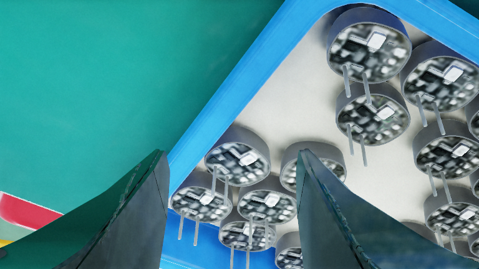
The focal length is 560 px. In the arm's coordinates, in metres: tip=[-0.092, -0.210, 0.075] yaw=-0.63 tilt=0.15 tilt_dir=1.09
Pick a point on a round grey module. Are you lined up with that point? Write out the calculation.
Round grey module: at (237, 169)
Where the gripper would land: (240, 5)
Offset right in the picture ≈ -0.001 m
Offset up in the picture ≈ -0.069 m
Picture right, in the arm's axes = (cos(yaw), sin(yaw)) = (cos(-0.63), sin(-0.63)) = (0.808, -0.589)
Picture up, in the arm's axes = (-sin(yaw), cos(yaw)) = (0.589, 0.808)
Move = offset right × picture right + offset up × picture up = -0.001 × (0.808, -0.589) + (-0.069) × (0.589, 0.808) = (-0.041, -0.055) m
Target = tip + move = (-0.092, -0.210) + (-0.041, -0.055) = (-0.133, -0.265) m
Distance to move = √((-0.041)² + (-0.055)²) = 0.069 m
Lined up (within 0.02 m)? 0.069 ≥ 0.02, so no
